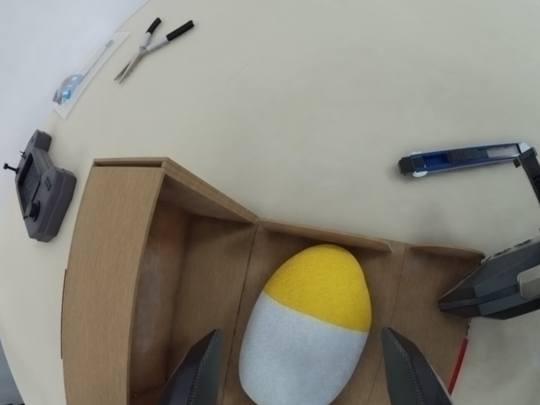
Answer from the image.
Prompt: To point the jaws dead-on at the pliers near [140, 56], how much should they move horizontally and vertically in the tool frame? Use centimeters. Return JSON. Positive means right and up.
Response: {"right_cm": -20.5, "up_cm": 18.5}

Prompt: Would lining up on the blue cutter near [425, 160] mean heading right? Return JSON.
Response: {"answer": true}

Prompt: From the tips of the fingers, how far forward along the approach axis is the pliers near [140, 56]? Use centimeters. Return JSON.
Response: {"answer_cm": 24.9}

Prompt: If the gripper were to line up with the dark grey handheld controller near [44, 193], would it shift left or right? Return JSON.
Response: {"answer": "left"}

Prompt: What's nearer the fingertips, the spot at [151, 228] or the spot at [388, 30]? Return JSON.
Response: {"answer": "spot at [151, 228]"}

